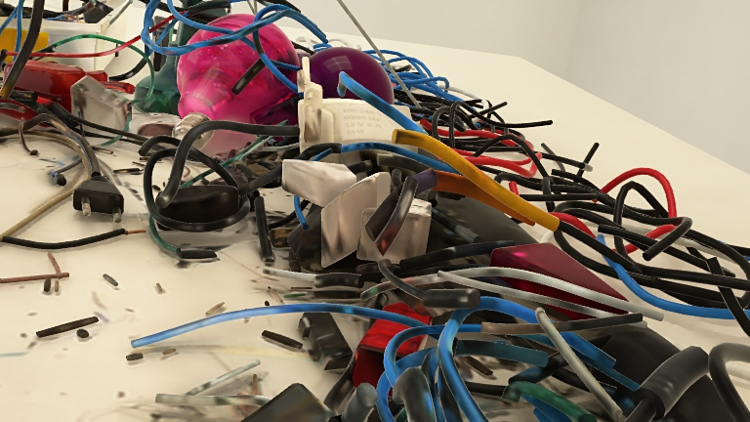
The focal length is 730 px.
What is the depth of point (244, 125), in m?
0.381
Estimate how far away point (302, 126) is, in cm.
44.7
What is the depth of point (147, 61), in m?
0.569
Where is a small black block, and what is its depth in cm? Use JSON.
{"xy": [317, 335], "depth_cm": 30.0}
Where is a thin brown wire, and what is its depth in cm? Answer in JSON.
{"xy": [7, 280], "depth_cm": 31.3}
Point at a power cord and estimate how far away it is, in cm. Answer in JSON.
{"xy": [102, 198], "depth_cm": 38.8}
